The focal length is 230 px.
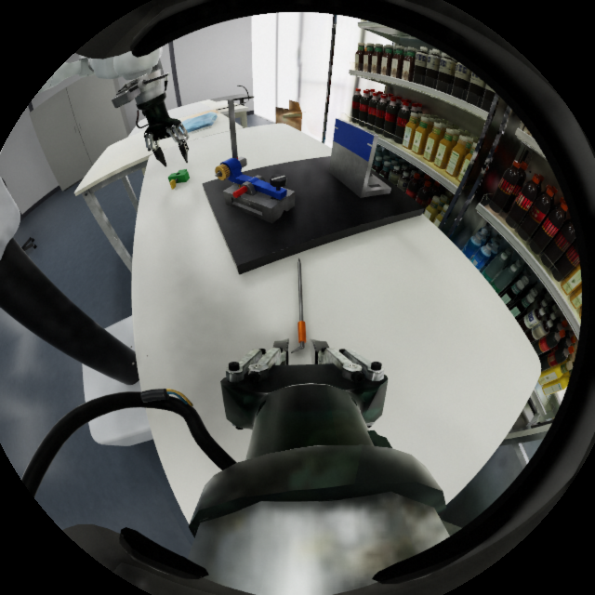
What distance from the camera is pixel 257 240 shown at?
1.076 ft

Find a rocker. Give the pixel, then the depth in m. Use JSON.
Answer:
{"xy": [270, 187], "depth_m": 0.333}

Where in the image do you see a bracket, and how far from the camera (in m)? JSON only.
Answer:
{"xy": [356, 144], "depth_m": 0.344}

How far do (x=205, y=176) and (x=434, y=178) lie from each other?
91.3 centimetres

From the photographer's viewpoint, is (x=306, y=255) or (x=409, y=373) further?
(x=306, y=255)

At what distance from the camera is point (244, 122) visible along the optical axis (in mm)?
1192

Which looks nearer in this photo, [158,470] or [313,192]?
[313,192]

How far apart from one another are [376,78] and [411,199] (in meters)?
0.966

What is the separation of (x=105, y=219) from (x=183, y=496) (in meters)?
1.152

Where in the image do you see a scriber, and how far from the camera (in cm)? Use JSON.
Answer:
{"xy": [301, 330], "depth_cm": 26.4}

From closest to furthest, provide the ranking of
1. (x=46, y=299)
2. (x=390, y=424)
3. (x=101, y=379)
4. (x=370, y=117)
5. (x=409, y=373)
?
(x=390, y=424), (x=409, y=373), (x=46, y=299), (x=101, y=379), (x=370, y=117)

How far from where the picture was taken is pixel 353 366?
12.1 cm

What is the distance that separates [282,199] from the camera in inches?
13.48

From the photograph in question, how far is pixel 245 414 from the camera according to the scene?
0.326ft

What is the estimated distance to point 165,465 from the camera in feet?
0.573

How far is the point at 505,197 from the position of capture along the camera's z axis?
1.858 feet

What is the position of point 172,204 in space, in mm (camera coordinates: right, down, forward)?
(-279, -208, 427)

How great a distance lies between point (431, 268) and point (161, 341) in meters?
0.431

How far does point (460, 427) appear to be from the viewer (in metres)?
0.203

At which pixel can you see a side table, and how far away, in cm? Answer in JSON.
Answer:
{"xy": [118, 155], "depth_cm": 73.0}

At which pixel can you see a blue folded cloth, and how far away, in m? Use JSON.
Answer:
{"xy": [209, 117], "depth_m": 0.832}

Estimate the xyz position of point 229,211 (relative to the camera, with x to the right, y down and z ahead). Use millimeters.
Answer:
(-120, -151, 369)
